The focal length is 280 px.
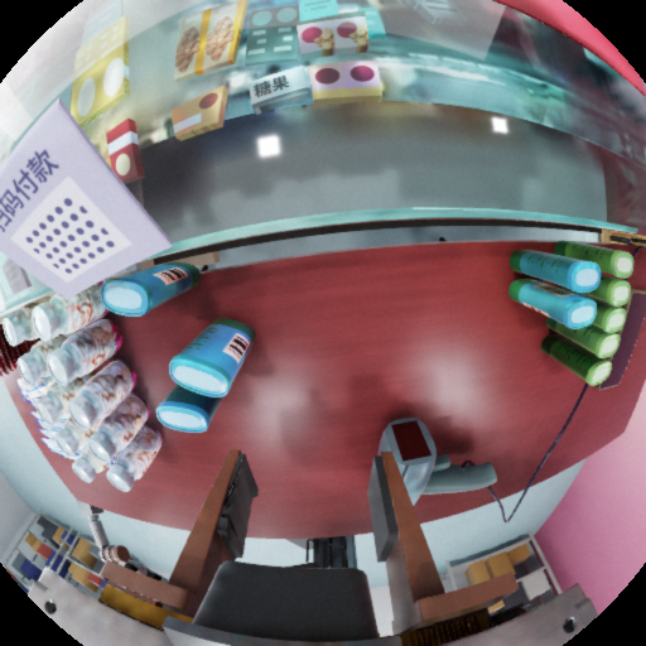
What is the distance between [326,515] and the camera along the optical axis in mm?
309

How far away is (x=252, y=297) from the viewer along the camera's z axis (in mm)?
213

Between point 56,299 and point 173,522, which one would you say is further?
point 173,522

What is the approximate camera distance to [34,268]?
0.086m

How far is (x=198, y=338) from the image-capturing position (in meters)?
0.175

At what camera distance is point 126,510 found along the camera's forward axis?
0.337 m

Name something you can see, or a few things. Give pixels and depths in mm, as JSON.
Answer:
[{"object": "payment code sign", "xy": [62, 188], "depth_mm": 63}, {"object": "jar", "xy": [106, 333], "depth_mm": 198}]

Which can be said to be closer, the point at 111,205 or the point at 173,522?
the point at 111,205

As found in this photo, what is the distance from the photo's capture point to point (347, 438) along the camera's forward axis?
26.0 centimetres

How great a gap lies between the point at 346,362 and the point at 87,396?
231 millimetres

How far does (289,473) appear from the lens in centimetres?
27.9

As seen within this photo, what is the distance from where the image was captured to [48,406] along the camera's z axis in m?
0.164

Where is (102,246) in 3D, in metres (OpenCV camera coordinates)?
(-0.101, -0.035, 0.095)

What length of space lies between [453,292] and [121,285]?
0.240m

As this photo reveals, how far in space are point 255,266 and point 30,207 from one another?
0.160 m

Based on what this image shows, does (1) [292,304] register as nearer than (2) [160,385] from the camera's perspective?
Yes

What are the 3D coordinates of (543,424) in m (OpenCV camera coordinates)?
(0.293, 0.135, 0.269)

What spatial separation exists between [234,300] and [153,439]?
0.608 ft
